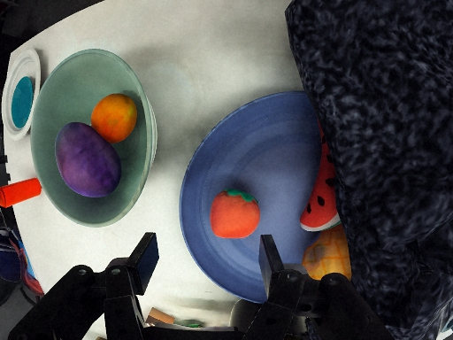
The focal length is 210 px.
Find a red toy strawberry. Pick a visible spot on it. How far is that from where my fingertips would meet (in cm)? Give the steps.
Where the fingertips would meet: at (209, 239), depth: about 13.2 cm
Red toy strawberry: at (239, 209), depth: about 18.2 cm
Ahead = object depth - fingertip depth = 18.2 - 13.2 = 5.0 cm
Right of the fingertips: about 2.3 cm
Down from the fingertips: about -1.1 cm
Distance = sqrt(ahead^2 + right^2 + down^2) = sqrt(5.0^2 + 2.3^2 + (-1.1)^2) = 5.6 cm
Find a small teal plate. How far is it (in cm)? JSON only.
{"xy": [19, 115], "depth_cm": 24.6}
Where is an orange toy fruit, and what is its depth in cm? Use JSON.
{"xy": [118, 108], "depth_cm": 17.2}
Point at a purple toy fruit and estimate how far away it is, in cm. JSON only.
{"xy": [72, 150], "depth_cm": 15.1}
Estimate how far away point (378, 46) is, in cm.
9.9
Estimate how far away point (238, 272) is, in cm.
24.2
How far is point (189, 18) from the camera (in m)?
0.20
